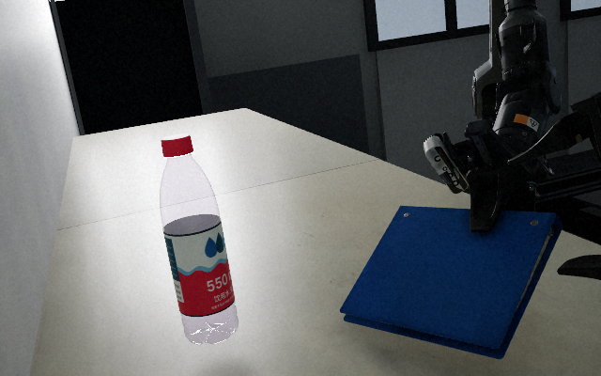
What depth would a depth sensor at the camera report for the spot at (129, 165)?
Approximately 167.4 cm.
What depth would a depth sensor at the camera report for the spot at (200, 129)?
Approximately 213.4 cm.
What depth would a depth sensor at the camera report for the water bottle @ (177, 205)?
Approximately 61.2 cm.
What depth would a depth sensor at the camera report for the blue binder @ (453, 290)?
Approximately 57.5 cm.
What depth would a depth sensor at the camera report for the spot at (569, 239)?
Approximately 80.6 cm.
